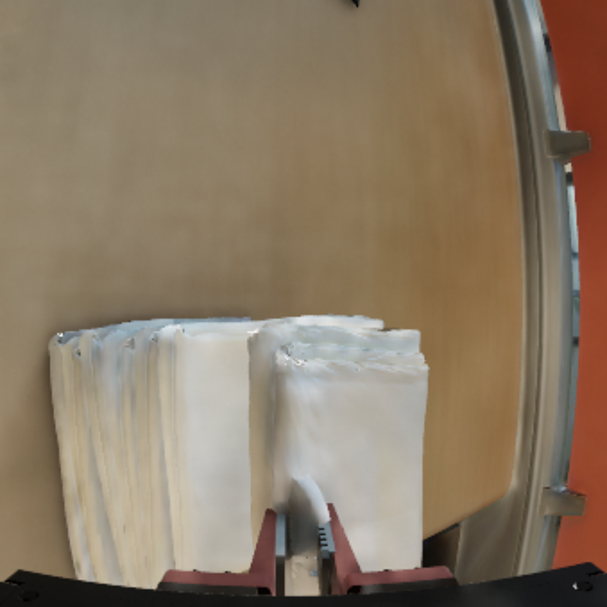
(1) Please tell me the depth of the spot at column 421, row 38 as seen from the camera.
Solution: ~56.4 cm
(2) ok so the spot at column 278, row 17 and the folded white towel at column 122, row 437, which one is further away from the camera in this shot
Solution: the spot at column 278, row 17
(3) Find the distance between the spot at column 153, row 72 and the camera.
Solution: ~32.3 cm
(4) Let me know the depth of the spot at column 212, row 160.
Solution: ~35.7 cm
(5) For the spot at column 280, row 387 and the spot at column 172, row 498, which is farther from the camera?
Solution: the spot at column 172, row 498
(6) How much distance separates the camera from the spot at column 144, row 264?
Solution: ~31.9 cm
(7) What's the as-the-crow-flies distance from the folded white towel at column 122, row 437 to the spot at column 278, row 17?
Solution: ~39.8 cm
